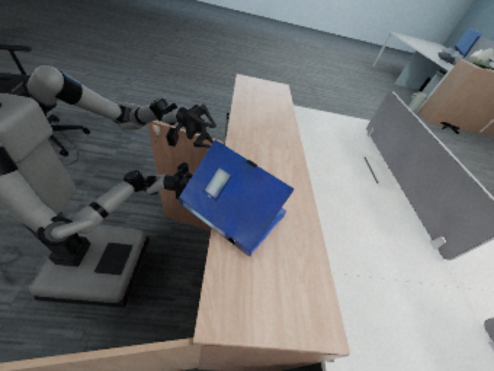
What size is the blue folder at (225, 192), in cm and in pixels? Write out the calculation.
Physical size ≈ 33.3 cm
Edge pixels: (194, 172), (275, 225)
Size in pixels = √((275 - 194)² + (225 - 172)²) = 97 px
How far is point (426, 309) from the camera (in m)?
0.854
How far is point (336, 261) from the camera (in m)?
0.922
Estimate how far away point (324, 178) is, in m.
1.269
